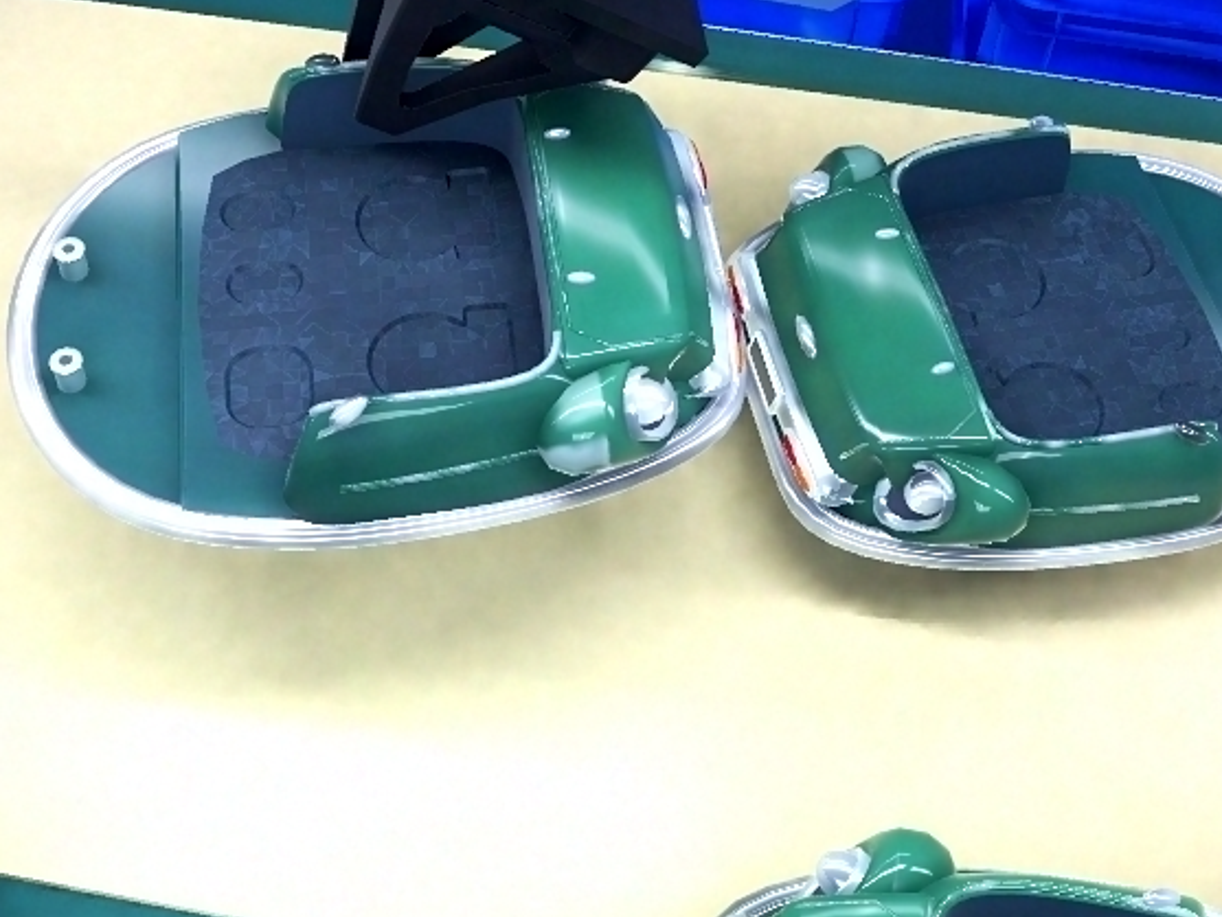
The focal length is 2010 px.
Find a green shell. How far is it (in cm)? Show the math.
Pixel: (488, 306)
Edge pixels: (8, 369), (717, 227)
Apparent size = sqrt((717 - 8)^2 + (369 - 227)^2) = 723 px
Real size: about 19.1 cm
Distance = focal length * real size / apparent size = 2010 * 19.1 / 723 = 53.1 cm
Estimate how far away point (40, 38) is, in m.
0.705
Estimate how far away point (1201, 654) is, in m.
0.581
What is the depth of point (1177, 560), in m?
0.600
